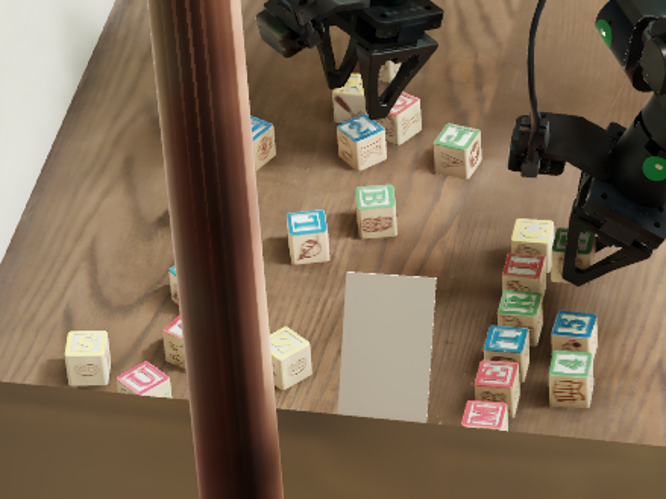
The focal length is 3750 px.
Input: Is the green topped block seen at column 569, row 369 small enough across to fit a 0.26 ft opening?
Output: Yes
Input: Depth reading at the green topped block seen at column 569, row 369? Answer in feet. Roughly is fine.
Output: 9 ft
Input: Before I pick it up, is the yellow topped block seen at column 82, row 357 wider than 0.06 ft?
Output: Yes
